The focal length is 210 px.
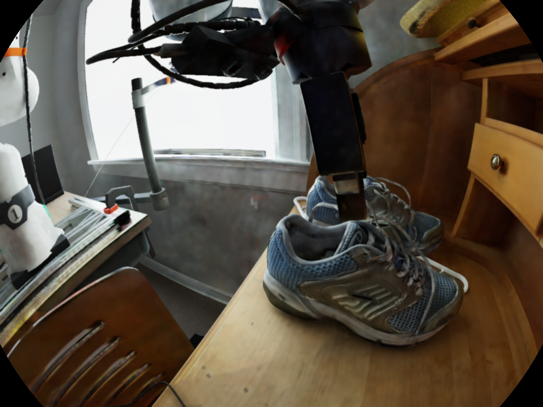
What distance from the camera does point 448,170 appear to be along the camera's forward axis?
34.6 centimetres

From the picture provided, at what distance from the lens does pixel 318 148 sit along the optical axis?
0.114 meters

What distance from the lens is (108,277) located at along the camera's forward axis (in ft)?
0.706

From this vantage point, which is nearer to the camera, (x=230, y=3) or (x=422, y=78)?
(x=230, y=3)

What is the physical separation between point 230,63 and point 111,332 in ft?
1.219

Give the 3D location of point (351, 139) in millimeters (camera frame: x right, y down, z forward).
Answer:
(43, -35, 104)

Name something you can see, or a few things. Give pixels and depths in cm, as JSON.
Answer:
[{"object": "grey blue shoe", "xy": [352, 258], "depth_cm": 18.0}, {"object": "white clothes hanger", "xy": [457, 276], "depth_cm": 23.2}]

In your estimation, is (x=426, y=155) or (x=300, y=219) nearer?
(x=300, y=219)

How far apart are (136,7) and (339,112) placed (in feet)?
0.916

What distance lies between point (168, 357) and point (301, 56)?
1.507 feet

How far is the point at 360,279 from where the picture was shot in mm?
182

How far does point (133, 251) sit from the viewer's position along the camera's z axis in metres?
0.442

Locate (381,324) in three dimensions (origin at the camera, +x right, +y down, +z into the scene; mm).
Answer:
(115, 126, 174)

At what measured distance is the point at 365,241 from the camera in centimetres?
19.9

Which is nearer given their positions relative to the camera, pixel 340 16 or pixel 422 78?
pixel 340 16

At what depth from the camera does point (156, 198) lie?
585 mm

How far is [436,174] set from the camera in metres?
0.362

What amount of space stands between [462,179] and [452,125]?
12.4 centimetres
